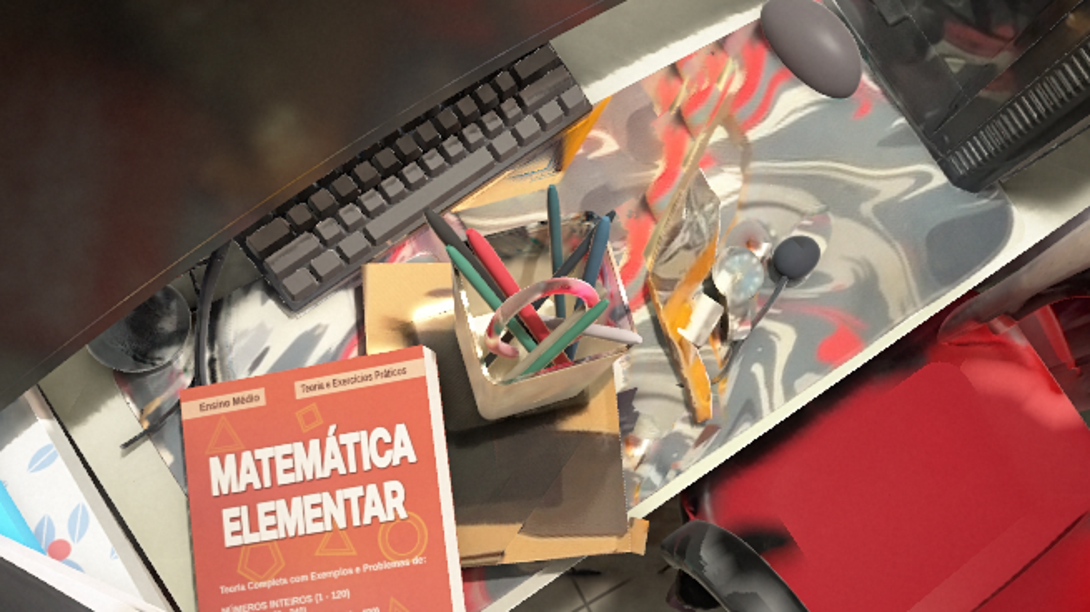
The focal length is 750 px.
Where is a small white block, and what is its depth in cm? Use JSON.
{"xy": [704, 315], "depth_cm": 59.2}
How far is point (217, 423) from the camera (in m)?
0.512
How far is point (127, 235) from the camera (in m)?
0.381
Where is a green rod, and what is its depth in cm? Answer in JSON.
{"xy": [596, 311], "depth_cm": 46.7}
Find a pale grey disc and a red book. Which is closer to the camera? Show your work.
Pale grey disc: pixel (741, 270), depth ≈ 60.5 cm
Red book: pixel (302, 577), depth ≈ 49.1 cm
Depths: 49.1 < 60.5
Closer to the camera: red book
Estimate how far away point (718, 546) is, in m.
0.754
